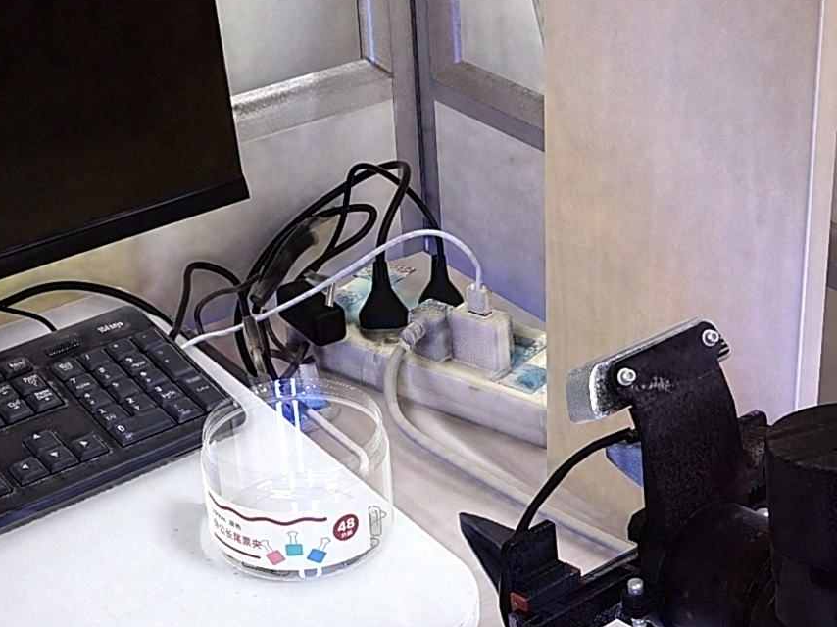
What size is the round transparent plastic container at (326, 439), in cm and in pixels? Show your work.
True span ≈ 10.0 cm
Edges: (203, 487), (390, 470)
Span in the image = √((390 - 203)² + (487 - 470)²) = 188 px
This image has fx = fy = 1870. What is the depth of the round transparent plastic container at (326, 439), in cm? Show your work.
Depth = focal length × true span / span in the image = 1870 × 10.0 / 188 = 99.5 cm
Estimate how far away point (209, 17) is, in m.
1.158
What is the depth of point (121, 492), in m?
1.084
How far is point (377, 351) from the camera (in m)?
1.269
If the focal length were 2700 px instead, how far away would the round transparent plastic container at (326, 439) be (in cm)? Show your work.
Depth = focal length × true span / span in the image = 2700 × 10.0 / 188 = 143.6 cm
